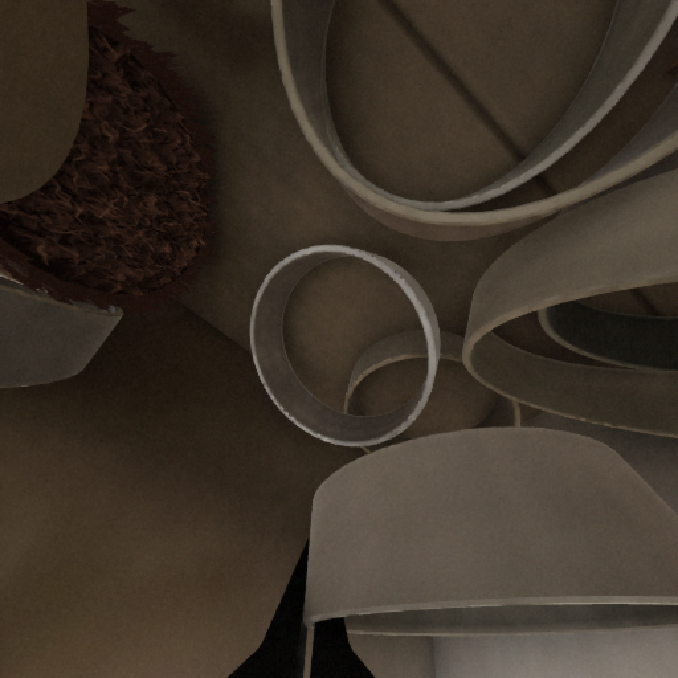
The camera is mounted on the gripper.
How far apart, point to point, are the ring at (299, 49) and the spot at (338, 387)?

Roughly 147 millimetres.

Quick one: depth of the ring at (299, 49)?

Roughly 58 millimetres.

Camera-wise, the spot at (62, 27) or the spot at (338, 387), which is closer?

The spot at (62, 27).

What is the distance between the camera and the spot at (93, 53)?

Roughly 63 millimetres.

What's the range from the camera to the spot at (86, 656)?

Roughly 61 millimetres.

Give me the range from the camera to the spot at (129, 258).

Roughly 89 millimetres.

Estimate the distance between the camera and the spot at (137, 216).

Roughly 85 millimetres.

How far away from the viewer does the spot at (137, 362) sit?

Roughly 115 millimetres.

